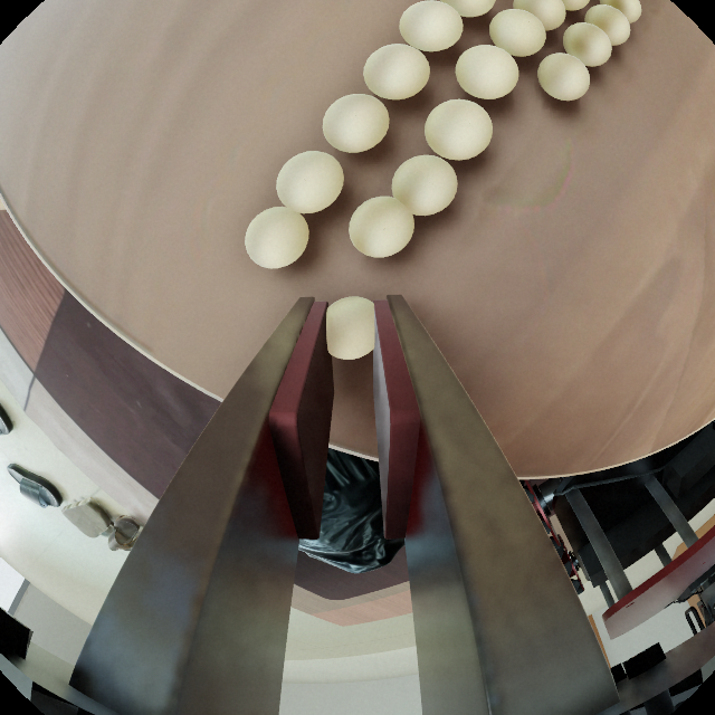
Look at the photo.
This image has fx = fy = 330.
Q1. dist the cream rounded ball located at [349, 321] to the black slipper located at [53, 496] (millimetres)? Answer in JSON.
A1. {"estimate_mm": 1105}

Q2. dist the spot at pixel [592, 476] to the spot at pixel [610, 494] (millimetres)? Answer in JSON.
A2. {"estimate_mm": 90}

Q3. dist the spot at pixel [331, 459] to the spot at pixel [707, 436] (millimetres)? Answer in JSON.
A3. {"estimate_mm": 626}

